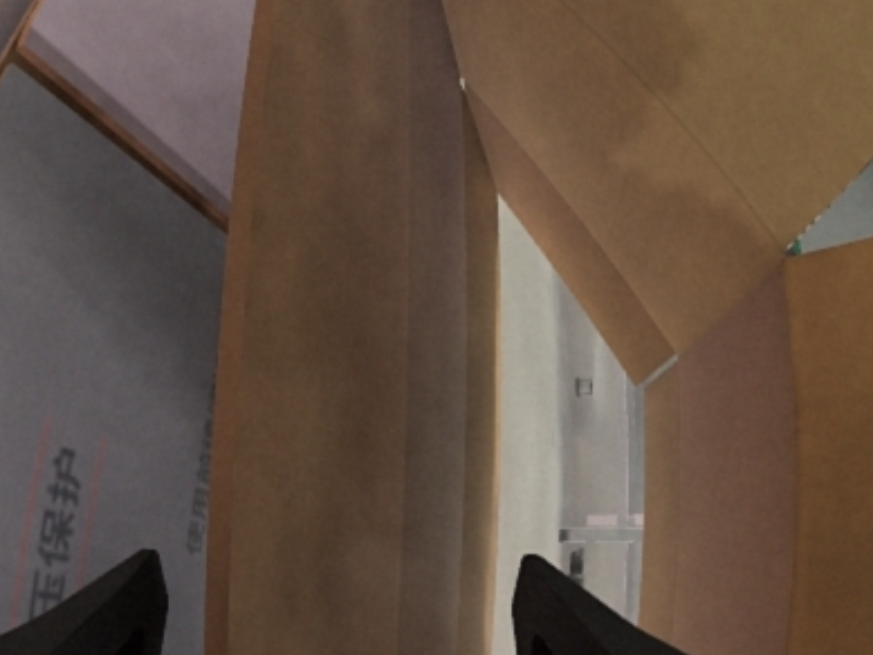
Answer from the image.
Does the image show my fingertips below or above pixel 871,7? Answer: below
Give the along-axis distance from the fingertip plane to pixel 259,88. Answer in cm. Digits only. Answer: 1.6
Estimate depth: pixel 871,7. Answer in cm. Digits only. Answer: 7.8
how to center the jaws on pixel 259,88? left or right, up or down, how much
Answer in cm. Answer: left: 1.2 and up: 8.3
